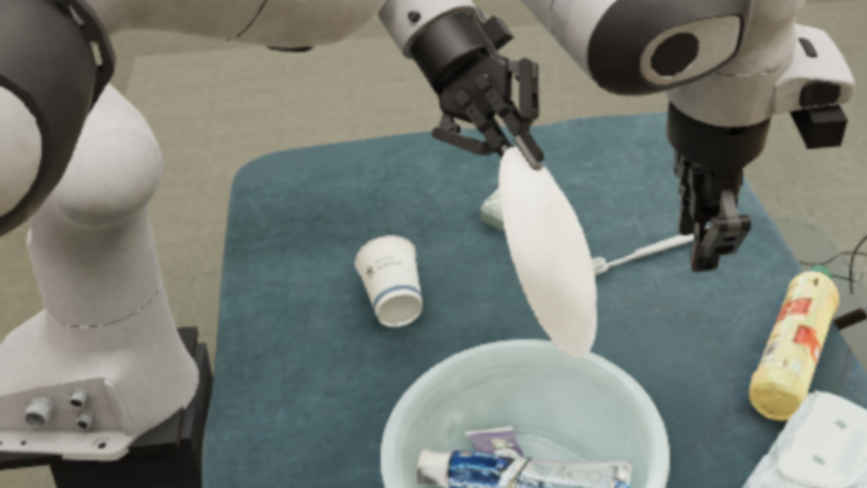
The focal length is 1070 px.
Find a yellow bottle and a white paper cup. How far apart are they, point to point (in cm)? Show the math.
Yellow bottle: pixel (791, 369), depth: about 111.7 cm
White paper cup: pixel (393, 286), depth: about 122.0 cm
Difference in the image plane: about 43.5 cm
Depth difference = 122.0 - 111.7 = 10.3 cm
Distance = sqrt(difference in the image plane^2 + depth difference^2) = sqrt(43.5^2 + 10.3^2) = 44.7 cm
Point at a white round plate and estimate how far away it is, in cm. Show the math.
Location: (542, 244)
Edges: (514, 147), (584, 356)
Size in the image = sqrt((584 - 514)^2 + (356 - 147)^2) = 220 px
Actual size: about 20.8 cm
Distance = focal length * actual size / size in the image = 1070 * 20.8 / 220 = 101.2 cm
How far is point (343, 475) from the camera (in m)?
1.060
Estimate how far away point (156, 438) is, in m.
1.082
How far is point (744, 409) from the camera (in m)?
1.144
